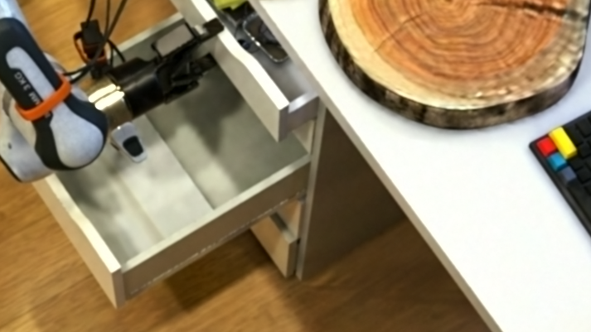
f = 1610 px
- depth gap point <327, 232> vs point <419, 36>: 0.6 m
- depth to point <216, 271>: 2.8 m
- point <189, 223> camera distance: 2.4 m
